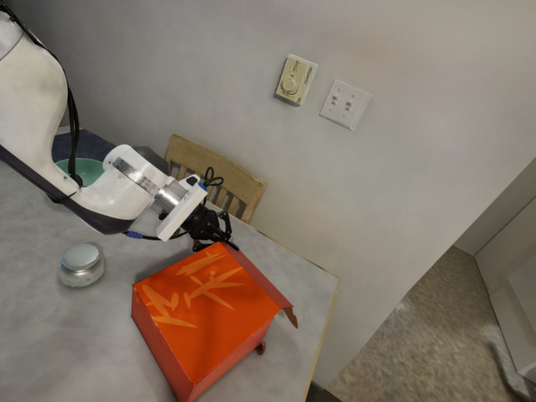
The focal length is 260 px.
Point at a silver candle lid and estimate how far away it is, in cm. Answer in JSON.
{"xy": [88, 255], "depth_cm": 56.1}
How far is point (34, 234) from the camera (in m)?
0.63
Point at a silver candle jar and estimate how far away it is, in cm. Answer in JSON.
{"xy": [66, 274], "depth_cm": 53.9}
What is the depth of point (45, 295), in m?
0.53
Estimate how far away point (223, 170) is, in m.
0.97
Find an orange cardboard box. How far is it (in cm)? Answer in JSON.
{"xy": [182, 329], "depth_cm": 45.5}
